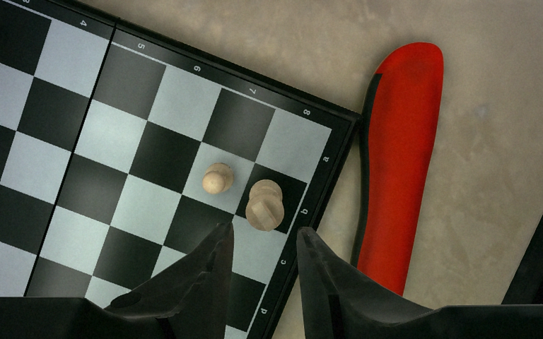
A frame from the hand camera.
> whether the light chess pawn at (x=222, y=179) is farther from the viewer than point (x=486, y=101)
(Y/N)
N
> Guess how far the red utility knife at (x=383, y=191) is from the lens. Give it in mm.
approx. 207 mm
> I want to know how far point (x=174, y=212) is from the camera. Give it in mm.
approx. 205 mm
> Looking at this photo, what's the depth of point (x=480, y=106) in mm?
approx. 217 mm
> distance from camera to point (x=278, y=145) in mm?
approx. 201 mm
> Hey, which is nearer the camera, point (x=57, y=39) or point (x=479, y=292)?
point (x=57, y=39)
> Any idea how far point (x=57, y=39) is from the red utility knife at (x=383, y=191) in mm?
approx. 196 mm
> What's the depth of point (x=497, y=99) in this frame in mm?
approx. 217 mm
